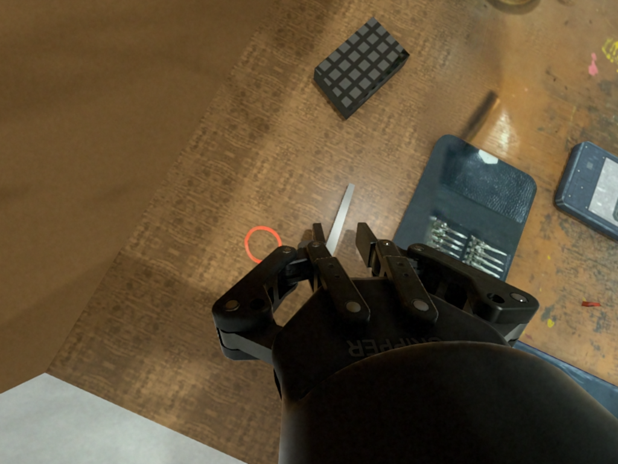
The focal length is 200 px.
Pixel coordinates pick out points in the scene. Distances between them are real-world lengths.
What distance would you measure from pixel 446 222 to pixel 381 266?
12.1 cm

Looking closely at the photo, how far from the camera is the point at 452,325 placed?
0.240 ft

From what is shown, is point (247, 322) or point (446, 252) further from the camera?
point (446, 252)

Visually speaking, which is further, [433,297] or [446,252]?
[446,252]

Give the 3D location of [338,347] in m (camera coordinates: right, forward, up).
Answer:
(0.010, 0.066, -0.038)

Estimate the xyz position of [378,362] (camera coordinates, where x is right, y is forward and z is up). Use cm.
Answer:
(1.4, 3.9, -2.6)

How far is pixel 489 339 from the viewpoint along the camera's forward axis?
0.224 feet

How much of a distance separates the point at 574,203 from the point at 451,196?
4.97 inches

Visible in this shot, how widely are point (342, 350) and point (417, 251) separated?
0.261 ft

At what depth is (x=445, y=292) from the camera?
4.24 inches

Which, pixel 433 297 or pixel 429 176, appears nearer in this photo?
pixel 433 297

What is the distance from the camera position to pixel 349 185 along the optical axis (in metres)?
0.185

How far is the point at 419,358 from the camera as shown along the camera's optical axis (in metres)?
0.037

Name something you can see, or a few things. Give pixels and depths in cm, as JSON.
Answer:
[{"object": "black rectangular block", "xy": [359, 67], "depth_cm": 19.0}, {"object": "screwdriver bit case", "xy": [487, 214], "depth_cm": 19.2}, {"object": "metal prying tweezers", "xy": [336, 226], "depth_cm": 17.9}]

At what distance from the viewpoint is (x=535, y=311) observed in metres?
0.080

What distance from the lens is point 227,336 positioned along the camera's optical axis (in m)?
0.078

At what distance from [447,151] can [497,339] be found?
18.7 centimetres

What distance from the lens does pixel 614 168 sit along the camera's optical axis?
0.204 m
